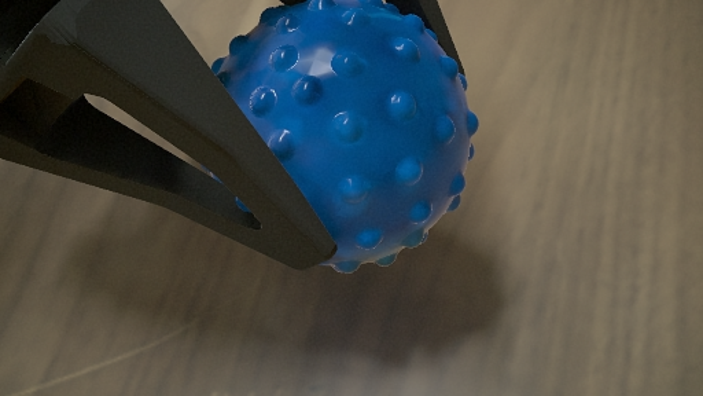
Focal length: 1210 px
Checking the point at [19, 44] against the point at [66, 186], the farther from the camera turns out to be the point at [66, 186].
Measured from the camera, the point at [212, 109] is 8.9 in away.
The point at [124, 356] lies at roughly 11.7 in from the camera.
